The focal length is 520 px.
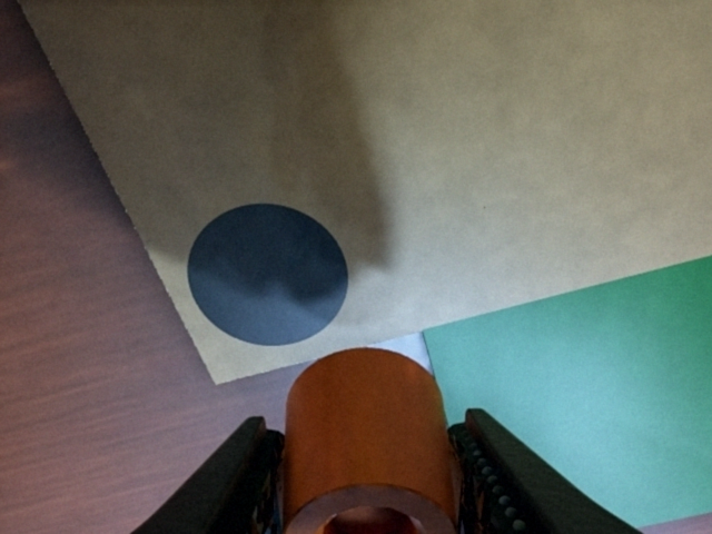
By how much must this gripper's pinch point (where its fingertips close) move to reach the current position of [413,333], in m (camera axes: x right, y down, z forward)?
(0.012, -0.016, 0.027)

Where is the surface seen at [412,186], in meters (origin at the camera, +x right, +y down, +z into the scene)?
(0.012, -0.017, 0.108)

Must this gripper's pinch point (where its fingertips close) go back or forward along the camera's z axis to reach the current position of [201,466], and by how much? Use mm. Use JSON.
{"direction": "back", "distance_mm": 23}

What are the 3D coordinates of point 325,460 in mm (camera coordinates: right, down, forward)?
(-4, 27, 73)

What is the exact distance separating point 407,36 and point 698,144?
2.51 inches

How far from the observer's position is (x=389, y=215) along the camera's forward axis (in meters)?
0.111

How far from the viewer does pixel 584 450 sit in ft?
0.466

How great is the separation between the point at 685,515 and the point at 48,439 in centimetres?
18.4

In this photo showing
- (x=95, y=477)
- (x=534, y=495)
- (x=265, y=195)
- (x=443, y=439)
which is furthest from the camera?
(x=95, y=477)

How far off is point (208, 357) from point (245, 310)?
16 mm

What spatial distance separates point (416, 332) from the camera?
0.406ft

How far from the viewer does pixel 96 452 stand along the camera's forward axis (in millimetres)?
142

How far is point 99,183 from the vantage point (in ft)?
0.358

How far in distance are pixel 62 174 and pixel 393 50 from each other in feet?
0.237

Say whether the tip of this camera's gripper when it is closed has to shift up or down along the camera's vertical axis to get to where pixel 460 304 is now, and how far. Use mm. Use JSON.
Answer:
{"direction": "up", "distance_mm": 23}

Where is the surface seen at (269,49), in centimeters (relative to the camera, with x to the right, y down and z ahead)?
(-1.6, -4.0, 9.6)

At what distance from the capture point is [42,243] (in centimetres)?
11.5

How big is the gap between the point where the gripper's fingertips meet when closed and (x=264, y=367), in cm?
4.0

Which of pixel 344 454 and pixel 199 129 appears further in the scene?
pixel 199 129

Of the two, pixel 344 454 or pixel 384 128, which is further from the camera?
pixel 384 128

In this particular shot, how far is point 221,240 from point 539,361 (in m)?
0.082

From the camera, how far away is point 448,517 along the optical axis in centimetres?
7.1

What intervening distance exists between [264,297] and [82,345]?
0.158 feet

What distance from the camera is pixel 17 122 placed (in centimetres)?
10.3

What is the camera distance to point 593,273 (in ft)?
0.388

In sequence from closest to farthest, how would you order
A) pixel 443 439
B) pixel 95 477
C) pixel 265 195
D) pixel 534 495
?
1. pixel 534 495
2. pixel 443 439
3. pixel 265 195
4. pixel 95 477

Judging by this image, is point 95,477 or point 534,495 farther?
point 95,477
